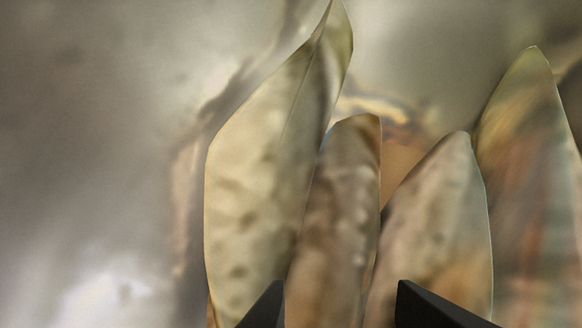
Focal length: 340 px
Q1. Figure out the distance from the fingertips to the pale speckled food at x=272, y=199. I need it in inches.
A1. 1.5 inches.

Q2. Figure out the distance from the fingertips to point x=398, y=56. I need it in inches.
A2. 3.6 inches.

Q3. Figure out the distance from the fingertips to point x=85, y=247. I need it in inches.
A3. 3.7 inches.

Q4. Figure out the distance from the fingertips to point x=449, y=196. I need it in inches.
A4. 2.0 inches.

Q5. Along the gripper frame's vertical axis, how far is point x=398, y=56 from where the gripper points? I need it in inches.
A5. 2.6 inches up.

